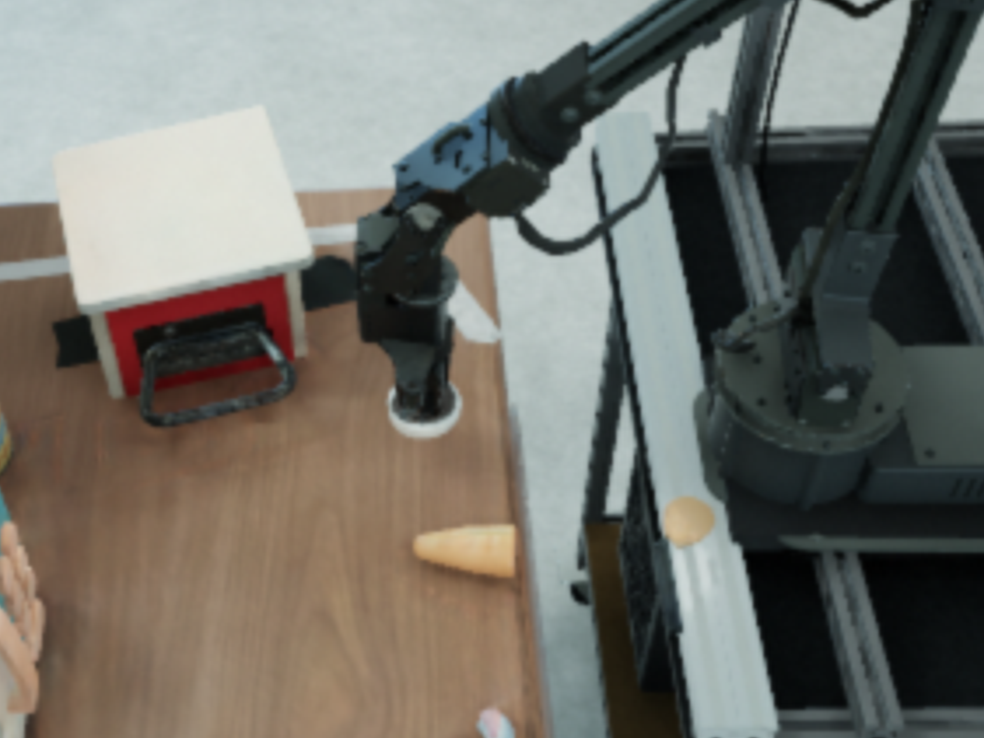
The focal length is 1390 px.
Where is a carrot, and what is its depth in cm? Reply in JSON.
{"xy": [470, 550], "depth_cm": 80.2}
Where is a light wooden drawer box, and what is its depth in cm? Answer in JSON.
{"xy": [239, 194], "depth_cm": 90.1}
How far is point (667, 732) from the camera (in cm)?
126.0
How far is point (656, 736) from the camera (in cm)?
125.8
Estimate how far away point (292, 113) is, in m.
2.138
